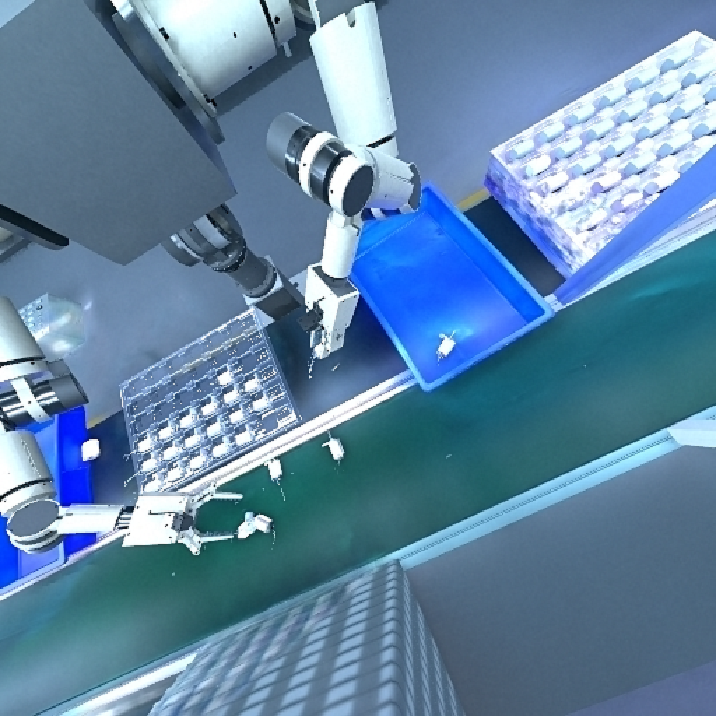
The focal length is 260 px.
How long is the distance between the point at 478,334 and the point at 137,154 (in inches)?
27.59

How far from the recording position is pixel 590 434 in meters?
0.521

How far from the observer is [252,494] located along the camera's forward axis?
64.7cm

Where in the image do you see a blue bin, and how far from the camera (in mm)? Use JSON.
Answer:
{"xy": [439, 249], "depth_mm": 673}

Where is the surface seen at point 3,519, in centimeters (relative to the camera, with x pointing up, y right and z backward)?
(-47.0, -103.1, -75.3)

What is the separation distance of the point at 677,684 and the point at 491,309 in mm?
1552

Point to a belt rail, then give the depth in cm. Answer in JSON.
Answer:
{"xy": [249, 464], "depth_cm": 65.7}

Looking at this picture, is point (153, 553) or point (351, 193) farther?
point (153, 553)

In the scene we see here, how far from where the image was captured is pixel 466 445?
566 mm

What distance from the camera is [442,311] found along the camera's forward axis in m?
0.633

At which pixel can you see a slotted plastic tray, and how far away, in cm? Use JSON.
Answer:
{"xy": [167, 382], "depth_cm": 75.2}

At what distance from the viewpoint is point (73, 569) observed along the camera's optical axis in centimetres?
71.1

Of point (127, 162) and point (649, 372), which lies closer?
point (127, 162)

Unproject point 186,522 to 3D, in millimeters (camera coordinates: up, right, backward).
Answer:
(-313, -327, -494)

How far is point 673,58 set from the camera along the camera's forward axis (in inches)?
21.73

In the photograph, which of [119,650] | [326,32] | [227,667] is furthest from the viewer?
[119,650]

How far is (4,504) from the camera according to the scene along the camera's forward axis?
0.439 metres

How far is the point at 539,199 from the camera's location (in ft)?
1.832

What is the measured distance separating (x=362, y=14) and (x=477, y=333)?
0.542 m

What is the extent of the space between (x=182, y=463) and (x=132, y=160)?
66.3 cm
